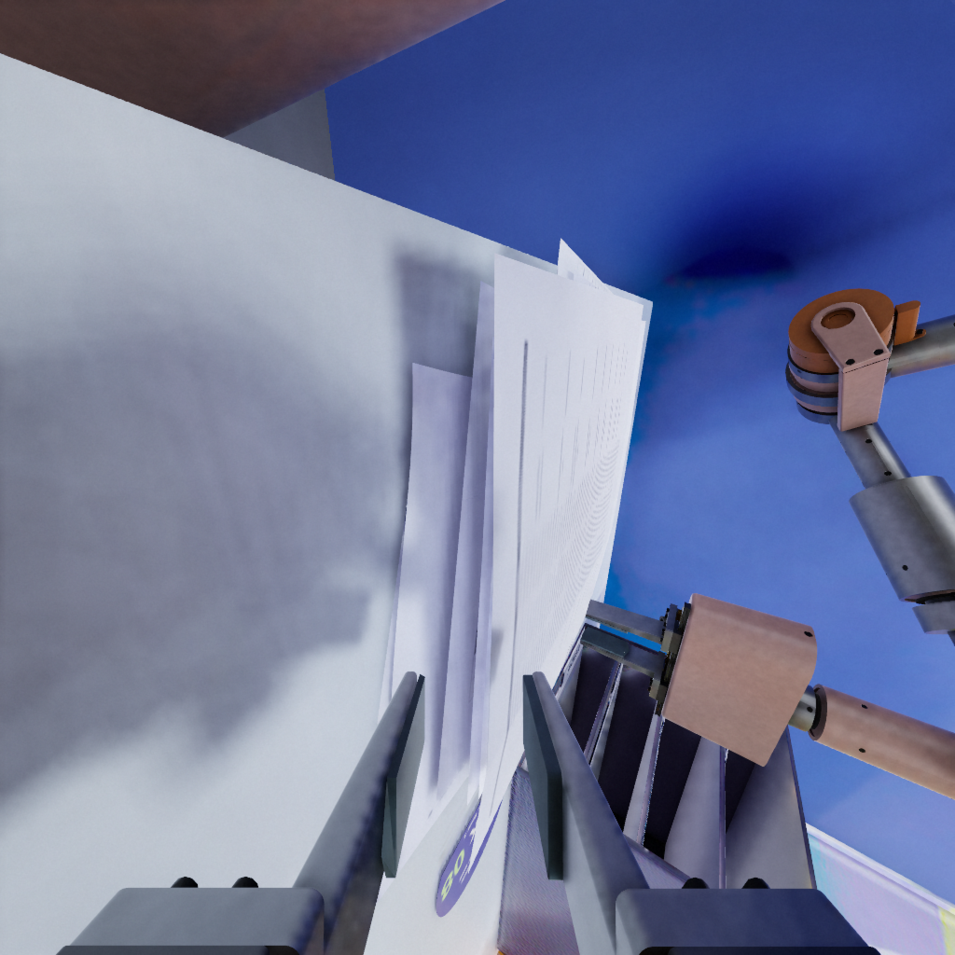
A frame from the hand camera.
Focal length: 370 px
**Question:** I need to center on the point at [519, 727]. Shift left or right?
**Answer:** right

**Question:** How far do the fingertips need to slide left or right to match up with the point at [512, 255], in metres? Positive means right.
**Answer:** 0.019

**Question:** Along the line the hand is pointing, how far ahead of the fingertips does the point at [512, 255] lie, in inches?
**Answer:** 2.4

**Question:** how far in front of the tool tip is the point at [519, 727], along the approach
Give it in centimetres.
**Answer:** 8.0

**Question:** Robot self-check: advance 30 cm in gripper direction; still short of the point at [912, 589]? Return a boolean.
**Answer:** False

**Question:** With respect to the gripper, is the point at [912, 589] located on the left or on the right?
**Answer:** right

